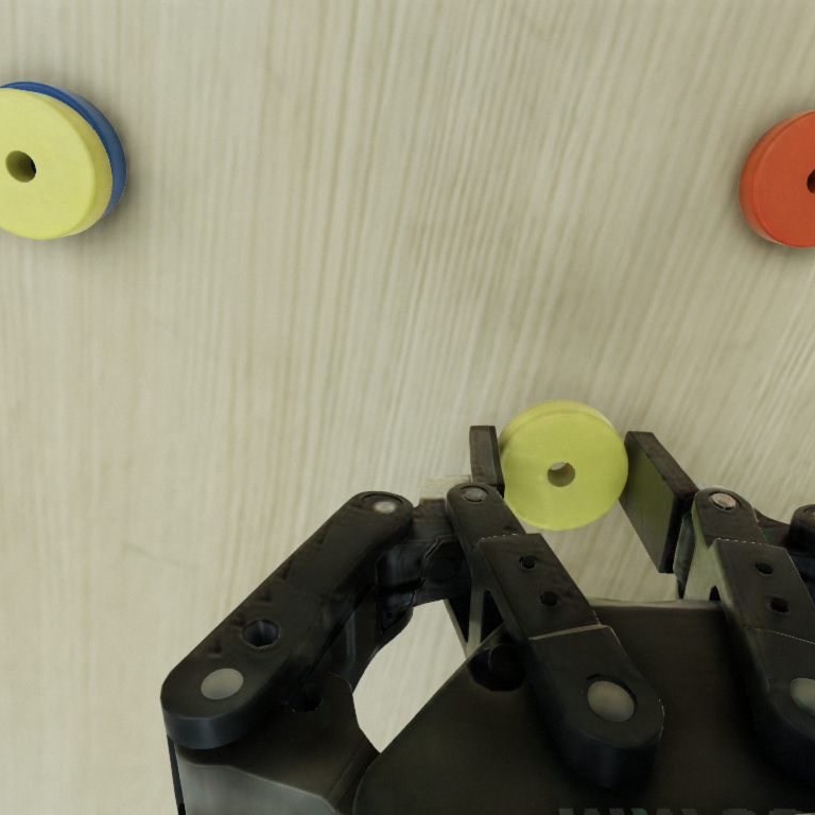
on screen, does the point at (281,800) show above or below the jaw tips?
below

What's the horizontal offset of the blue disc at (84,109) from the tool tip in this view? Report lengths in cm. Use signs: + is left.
13

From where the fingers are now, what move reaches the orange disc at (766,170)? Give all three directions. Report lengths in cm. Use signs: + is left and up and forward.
-6, 8, 2

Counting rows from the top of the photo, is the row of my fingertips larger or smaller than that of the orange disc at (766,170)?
larger

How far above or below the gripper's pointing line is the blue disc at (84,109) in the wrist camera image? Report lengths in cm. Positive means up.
9

